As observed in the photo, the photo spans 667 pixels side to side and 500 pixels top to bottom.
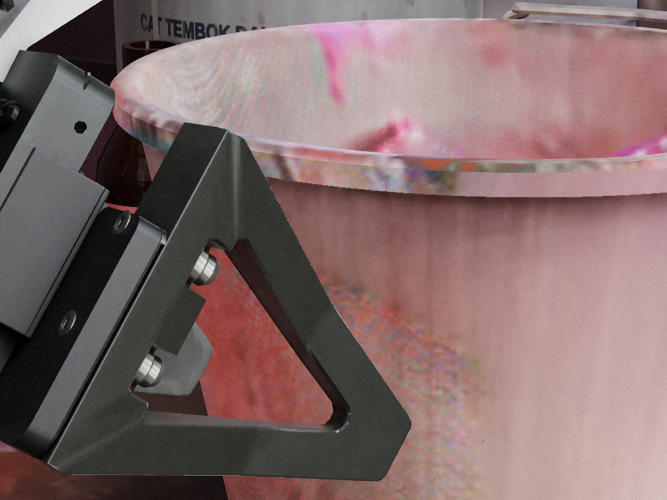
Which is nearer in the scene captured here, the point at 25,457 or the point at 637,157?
the point at 637,157

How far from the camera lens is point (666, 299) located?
25.15 inches

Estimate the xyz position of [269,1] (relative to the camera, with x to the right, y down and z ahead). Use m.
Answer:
(-0.028, -0.106, 0.961)

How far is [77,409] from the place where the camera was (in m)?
0.394

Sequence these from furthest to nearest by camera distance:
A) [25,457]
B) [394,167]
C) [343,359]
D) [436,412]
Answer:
[25,457] → [436,412] → [394,167] → [343,359]

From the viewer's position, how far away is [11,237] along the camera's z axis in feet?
1.330

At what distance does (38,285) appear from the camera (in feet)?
1.341

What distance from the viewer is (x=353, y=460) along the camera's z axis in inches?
17.33

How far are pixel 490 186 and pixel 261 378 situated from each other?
0.110 meters

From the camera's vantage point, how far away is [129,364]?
39.9 cm

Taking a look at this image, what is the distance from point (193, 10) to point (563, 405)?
15.02 inches

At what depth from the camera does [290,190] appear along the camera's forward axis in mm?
633

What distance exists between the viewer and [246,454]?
1.397 ft

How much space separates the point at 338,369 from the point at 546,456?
0.755 feet

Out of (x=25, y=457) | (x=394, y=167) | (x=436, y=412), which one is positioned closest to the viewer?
(x=394, y=167)

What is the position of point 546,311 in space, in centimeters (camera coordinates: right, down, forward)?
(6.0, 1.7, 63.0)

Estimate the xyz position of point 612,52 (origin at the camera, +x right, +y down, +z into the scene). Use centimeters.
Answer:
(10.1, -7.2, 81.7)

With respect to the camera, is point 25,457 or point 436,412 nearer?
point 436,412

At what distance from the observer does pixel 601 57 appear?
819mm

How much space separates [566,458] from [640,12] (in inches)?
8.48

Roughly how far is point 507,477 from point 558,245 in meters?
0.077

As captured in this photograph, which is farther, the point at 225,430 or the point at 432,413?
the point at 432,413

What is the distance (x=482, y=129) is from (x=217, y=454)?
426 millimetres
